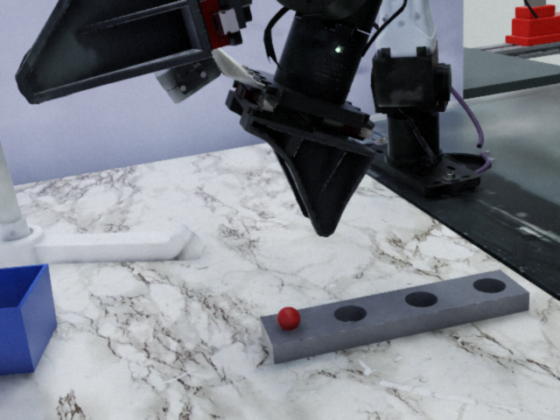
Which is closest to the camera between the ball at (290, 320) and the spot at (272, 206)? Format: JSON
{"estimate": "ball at (290, 320)"}
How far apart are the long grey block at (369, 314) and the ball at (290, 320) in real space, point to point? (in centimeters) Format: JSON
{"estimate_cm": 6.2}
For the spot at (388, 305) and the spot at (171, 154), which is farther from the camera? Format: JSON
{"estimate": "spot at (171, 154)"}
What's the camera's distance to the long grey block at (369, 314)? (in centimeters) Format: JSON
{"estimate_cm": 52.6}
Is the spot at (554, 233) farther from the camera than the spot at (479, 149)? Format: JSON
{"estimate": false}
